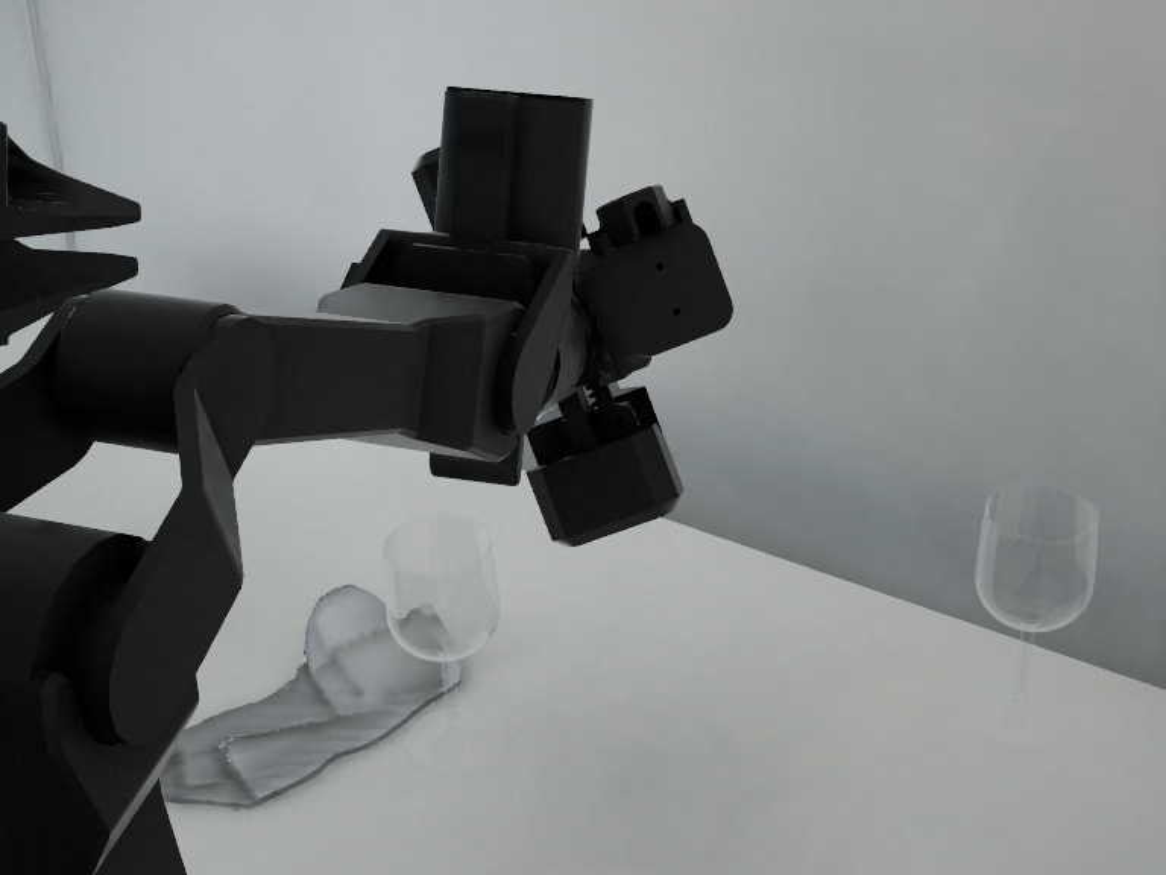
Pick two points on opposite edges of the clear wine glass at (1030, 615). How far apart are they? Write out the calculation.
True span ≈ 14.1 cm
Endpoints: (1017, 751), (1044, 481)
Span in the image = √((1044 − 1017)² + (751 − 481)²) = 271 px
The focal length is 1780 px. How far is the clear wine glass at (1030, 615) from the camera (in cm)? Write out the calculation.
Distance = focal length × true span ÷ span in the image = 1780 × 14.1 ÷ 271 = 92.6 cm
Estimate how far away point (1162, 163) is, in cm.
102.3
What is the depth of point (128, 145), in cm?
154.4
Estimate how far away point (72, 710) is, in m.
0.378
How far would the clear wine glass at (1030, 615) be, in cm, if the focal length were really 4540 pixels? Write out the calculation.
Distance = focal length × true span ÷ span in the image = 4540 × 14.1 ÷ 271 = 236.2 cm
